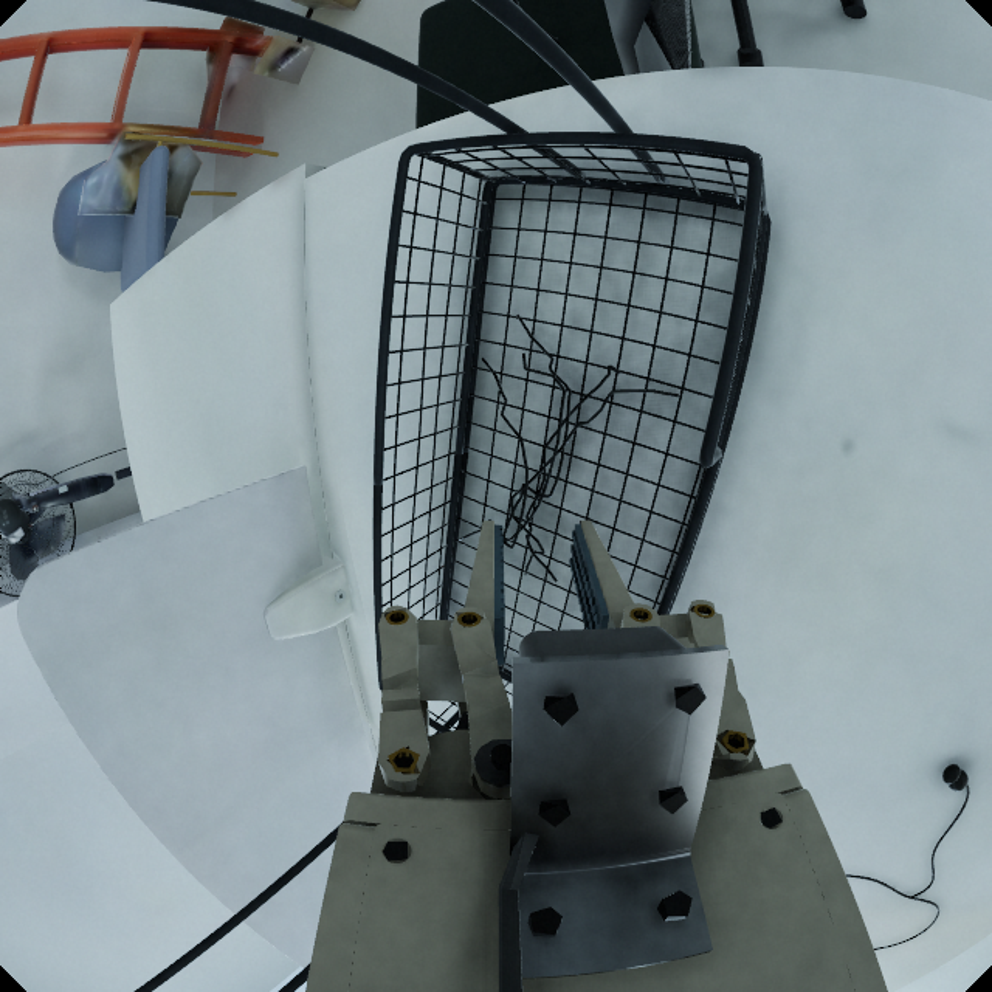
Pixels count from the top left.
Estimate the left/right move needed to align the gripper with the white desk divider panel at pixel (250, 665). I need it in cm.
left 17.6
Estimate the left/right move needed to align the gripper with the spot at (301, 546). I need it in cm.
left 14.5
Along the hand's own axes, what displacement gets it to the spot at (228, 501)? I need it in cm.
left 17.1, then down 1.4, then forward 6.7
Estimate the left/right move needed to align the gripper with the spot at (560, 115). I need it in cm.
right 1.1
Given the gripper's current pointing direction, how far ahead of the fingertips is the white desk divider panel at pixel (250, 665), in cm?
4.2
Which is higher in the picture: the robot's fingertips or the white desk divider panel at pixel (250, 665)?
the robot's fingertips
